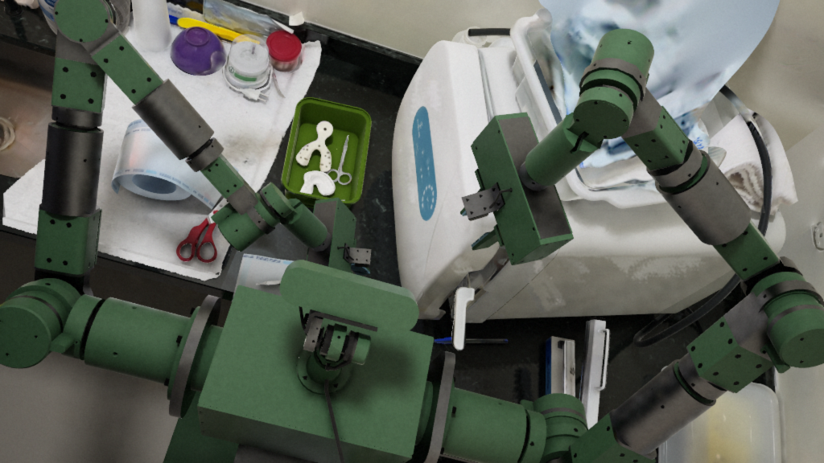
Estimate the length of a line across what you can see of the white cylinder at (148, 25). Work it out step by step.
True size ≈ 6.8 cm
Endpoints: (134, 27), (169, 23)
Apparent size = √((169 - 134)² + (27 - 23)²) = 35 px
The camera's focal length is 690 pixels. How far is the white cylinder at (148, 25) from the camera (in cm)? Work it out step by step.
Depth = focal length × true size / apparent size = 690 × 6.8 / 35 = 134.1 cm
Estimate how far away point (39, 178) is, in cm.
126.1
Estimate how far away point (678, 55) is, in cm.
105.4
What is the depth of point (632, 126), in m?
0.66
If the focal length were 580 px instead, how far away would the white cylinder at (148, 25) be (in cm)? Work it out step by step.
Depth = focal length × true size / apparent size = 580 × 6.8 / 35 = 112.7 cm
